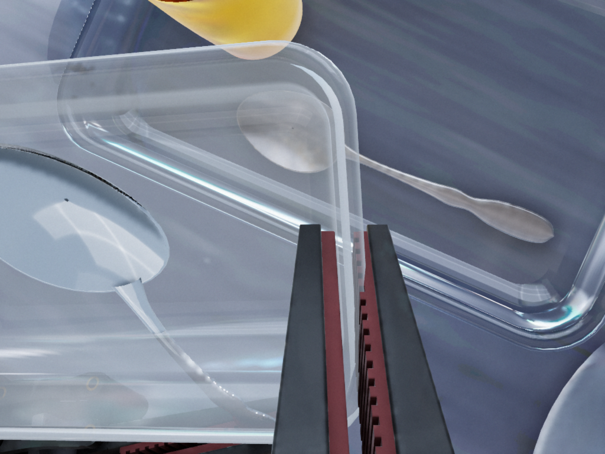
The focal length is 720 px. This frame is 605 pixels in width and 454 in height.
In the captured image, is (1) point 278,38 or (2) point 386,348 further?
(1) point 278,38

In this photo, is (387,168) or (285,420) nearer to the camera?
(285,420)

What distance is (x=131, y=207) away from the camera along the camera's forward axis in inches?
6.42

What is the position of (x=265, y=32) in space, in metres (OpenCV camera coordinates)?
(-0.018, -0.093, 0.345)

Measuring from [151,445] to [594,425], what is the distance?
20.4 centimetres

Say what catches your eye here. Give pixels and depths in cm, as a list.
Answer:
- metal spoon [54,238]: 17.5 cm

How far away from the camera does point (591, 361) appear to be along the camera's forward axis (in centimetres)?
32.8

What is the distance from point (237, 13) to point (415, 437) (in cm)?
23.5

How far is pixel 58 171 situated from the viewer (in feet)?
0.512

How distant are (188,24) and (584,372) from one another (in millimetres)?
237

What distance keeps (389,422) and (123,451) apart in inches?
7.26

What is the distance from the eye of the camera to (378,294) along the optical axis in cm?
13.8

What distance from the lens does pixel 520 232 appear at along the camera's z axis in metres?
0.356

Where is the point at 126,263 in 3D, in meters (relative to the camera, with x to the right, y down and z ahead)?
(-0.045, 0.009, 0.182)

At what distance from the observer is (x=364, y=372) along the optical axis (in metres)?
0.128

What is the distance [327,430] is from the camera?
11.1cm

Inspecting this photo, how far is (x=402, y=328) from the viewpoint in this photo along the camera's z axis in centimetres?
13.0

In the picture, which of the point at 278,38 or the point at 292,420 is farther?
the point at 278,38
